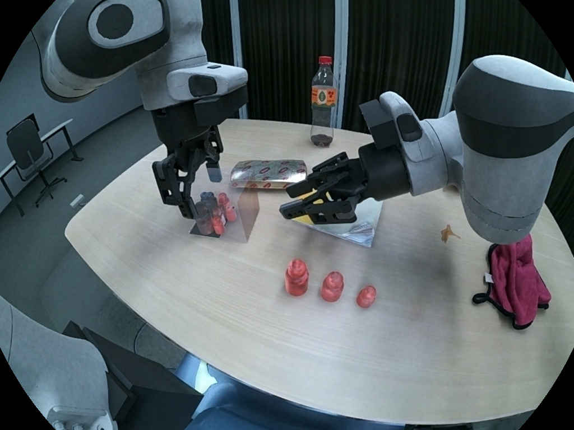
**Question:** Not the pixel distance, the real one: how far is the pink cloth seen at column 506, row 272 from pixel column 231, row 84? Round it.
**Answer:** 48cm

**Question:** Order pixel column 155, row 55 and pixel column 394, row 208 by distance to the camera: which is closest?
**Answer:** pixel column 155, row 55

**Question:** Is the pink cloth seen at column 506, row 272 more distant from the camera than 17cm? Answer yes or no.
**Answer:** yes

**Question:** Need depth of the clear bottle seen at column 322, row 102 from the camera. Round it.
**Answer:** 47cm

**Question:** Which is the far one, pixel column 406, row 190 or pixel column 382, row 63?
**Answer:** pixel column 382, row 63

